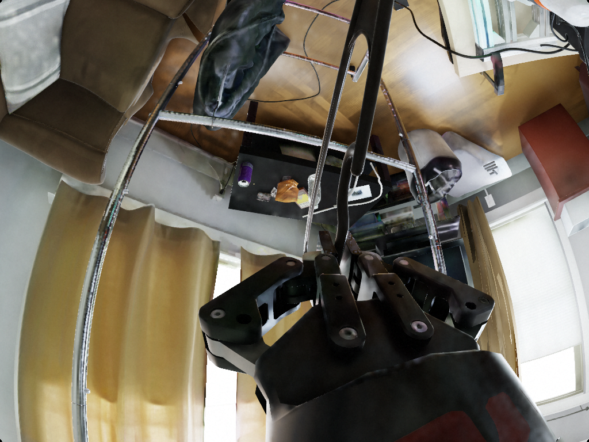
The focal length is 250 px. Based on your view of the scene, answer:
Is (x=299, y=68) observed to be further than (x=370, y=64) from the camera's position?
Yes

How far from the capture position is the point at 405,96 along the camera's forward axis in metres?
1.311

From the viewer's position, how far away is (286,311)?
119 mm

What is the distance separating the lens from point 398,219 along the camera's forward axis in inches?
76.92

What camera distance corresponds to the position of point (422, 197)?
1.997ft

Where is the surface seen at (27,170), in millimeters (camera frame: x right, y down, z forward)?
(-1495, -282, 819)

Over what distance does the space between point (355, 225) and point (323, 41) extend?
1441mm

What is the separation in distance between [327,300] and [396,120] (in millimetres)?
827

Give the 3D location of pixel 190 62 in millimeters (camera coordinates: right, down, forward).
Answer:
(-305, -465, 597)

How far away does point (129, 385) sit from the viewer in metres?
0.789

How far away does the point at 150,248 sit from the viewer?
3.739 feet

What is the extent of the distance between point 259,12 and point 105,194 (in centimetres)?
118.8

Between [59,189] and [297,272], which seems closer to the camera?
[297,272]

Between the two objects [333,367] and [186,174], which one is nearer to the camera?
[333,367]

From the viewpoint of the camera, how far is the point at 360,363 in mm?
67

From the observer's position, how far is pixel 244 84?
2.368 ft

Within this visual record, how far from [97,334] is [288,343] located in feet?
4.003
